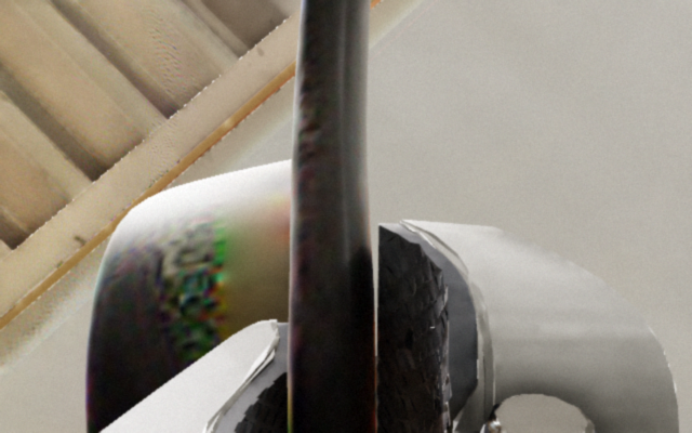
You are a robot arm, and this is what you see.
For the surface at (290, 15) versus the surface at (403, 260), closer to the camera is the surface at (403, 260).
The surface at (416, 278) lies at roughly 82 mm from the camera.
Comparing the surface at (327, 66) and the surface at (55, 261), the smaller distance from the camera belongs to the surface at (327, 66).
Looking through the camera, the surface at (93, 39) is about 486 mm away.
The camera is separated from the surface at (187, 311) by 138 mm.
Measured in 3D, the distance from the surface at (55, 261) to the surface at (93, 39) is 144 mm.
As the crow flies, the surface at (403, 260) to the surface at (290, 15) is 444 mm.
